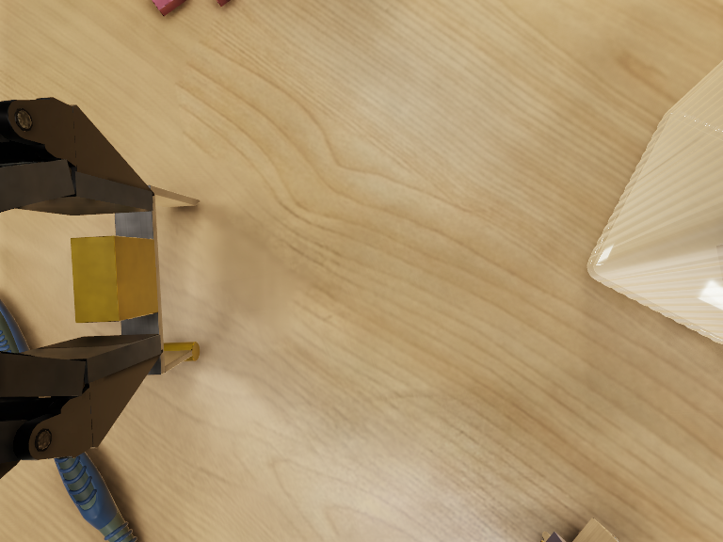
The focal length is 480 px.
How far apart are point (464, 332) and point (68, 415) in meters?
0.140

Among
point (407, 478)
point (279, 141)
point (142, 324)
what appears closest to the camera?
point (142, 324)

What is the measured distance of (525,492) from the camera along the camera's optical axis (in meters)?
0.188

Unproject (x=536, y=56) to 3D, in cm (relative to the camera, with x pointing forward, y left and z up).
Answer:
(20.9, -7.5, 9.3)

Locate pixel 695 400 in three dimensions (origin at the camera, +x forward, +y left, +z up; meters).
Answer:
(0.188, -0.130, -0.050)

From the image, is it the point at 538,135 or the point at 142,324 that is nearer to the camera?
the point at 142,324

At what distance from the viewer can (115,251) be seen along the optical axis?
146 mm

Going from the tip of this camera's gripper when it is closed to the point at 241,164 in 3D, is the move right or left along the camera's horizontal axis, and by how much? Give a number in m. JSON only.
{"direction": "right", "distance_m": 0.025}

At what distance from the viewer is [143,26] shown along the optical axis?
0.225m

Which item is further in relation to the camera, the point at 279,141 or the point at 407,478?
the point at 279,141

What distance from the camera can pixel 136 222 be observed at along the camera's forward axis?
0.557 ft

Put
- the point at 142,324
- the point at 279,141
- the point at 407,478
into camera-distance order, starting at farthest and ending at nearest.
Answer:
the point at 279,141
the point at 407,478
the point at 142,324

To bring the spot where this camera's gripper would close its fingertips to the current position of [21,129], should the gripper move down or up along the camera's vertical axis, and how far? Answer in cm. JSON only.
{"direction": "up", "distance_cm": 3.0}

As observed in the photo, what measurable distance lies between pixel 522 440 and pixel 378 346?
0.222 feet

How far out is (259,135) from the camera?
214 mm

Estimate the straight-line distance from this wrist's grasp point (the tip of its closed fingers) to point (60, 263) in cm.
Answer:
8.3

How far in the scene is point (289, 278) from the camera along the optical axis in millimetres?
205

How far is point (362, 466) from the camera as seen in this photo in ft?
0.637

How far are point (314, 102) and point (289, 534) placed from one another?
0.596 ft

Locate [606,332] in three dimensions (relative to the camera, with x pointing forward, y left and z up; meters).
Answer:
(0.193, -0.098, -0.025)

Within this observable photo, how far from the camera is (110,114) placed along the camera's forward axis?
0.724ft

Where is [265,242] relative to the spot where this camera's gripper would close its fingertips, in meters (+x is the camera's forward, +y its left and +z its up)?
(0.055, -0.036, 0.014)

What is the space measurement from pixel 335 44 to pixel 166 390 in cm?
16.8

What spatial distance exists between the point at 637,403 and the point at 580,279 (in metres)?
0.052

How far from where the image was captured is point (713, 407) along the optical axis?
7.35 inches

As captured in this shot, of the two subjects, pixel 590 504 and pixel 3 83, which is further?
pixel 3 83

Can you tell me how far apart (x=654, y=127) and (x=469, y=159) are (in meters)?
0.077
